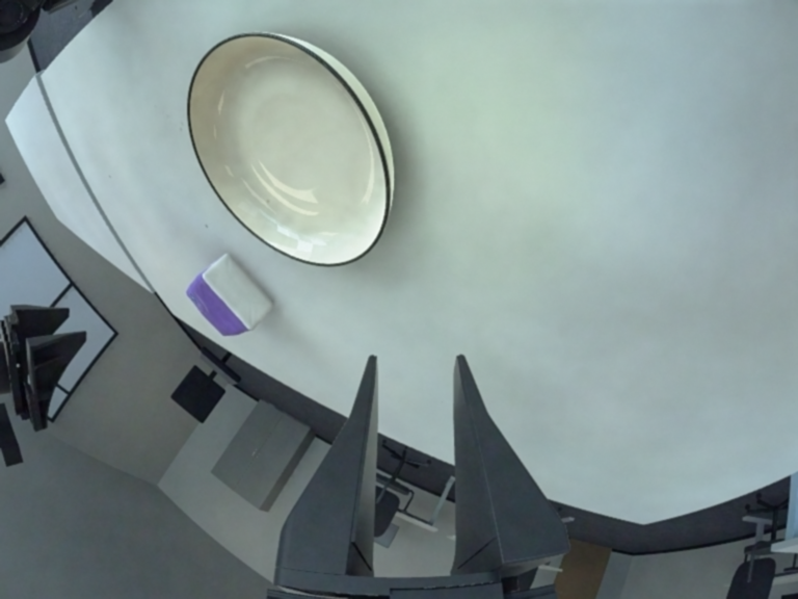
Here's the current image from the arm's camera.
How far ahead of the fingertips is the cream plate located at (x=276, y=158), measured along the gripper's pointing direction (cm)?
roughly 16.5 cm
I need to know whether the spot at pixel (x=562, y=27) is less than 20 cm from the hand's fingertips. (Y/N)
Y
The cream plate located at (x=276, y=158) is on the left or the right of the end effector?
left
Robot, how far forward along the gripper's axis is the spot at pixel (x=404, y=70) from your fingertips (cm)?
roughly 11.1 cm
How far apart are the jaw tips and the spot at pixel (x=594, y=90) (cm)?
roughly 14.9 cm
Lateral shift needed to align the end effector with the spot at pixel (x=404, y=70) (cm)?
0.4 cm to the left
